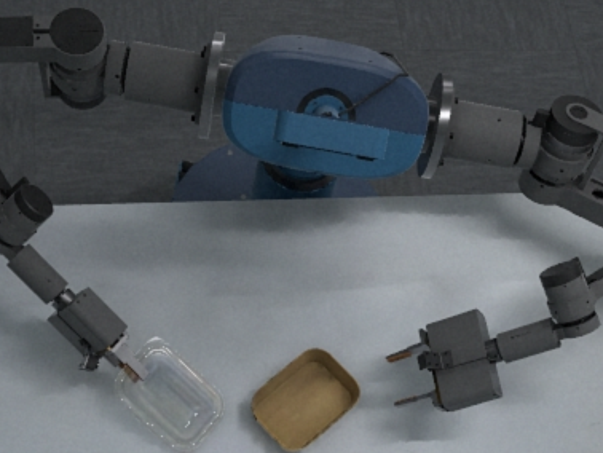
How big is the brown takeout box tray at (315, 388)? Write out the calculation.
True size ≈ 16.1 cm
Edges: (267, 432), (342, 366)
Size in pixels = √((342 − 267)² + (432 − 366)²) = 100 px
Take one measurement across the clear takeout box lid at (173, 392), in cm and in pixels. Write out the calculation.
True size ≈ 12.5 cm
Edges: (144, 425), (196, 367)
Size in pixels = √((196 − 144)² + (425 − 367)²) = 78 px
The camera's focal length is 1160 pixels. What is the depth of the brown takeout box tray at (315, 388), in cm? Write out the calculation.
Depth = focal length × true size / size in pixels = 1160 × 16.1 / 100 = 186.8 cm
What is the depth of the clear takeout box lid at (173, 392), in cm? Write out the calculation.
Depth = focal length × true size / size in pixels = 1160 × 12.5 / 78 = 185.9 cm
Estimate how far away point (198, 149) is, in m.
2.977
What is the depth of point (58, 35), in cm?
172.1
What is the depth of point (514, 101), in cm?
317.2
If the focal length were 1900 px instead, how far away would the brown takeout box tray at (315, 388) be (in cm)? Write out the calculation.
Depth = focal length × true size / size in pixels = 1900 × 16.1 / 100 = 305.9 cm
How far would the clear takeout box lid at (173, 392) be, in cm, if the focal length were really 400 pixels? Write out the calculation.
Depth = focal length × true size / size in pixels = 400 × 12.5 / 78 = 64.1 cm
